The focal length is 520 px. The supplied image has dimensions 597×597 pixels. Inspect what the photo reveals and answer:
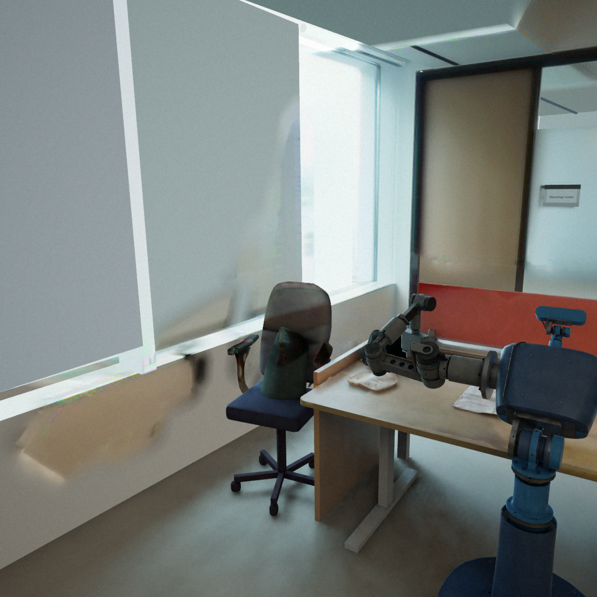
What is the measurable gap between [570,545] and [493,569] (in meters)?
0.768

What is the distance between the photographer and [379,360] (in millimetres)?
2013

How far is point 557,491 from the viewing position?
9.304 feet

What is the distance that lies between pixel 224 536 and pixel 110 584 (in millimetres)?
541

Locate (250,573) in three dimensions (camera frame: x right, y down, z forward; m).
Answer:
(-0.211, 1.215, 2.269)

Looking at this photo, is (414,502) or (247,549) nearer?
(247,549)

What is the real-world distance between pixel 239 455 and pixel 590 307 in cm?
216.5

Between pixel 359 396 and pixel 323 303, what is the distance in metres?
0.700

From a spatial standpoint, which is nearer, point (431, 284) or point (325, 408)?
point (325, 408)

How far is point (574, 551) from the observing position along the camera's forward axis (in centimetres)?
237.6

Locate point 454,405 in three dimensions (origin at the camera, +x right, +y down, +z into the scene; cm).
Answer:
(66.5, 45.6, 219.3)

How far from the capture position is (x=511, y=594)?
1.612 metres

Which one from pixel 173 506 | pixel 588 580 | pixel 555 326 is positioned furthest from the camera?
pixel 173 506

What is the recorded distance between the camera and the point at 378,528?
2.552 meters

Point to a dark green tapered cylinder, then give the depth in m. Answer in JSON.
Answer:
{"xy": [279, 364], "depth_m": 2.758}

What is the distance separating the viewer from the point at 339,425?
267.6cm

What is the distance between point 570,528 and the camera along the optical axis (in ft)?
8.324

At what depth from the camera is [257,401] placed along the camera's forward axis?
8.934 ft

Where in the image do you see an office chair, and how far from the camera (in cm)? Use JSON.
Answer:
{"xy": [281, 416], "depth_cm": 255.8}
